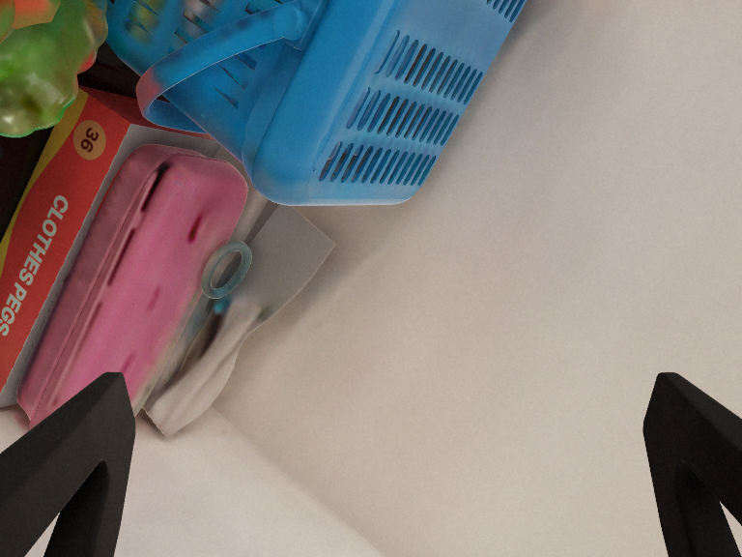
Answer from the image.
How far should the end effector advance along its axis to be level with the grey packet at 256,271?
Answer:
around 0.283 m
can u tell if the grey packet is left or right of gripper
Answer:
left
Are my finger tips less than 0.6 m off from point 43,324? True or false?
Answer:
true
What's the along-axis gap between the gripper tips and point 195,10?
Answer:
around 0.241 m
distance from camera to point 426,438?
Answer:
around 0.486 m
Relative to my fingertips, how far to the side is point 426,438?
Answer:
right: 0.031 m
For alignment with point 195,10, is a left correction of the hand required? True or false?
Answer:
true
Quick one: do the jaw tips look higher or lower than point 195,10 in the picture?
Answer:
lower
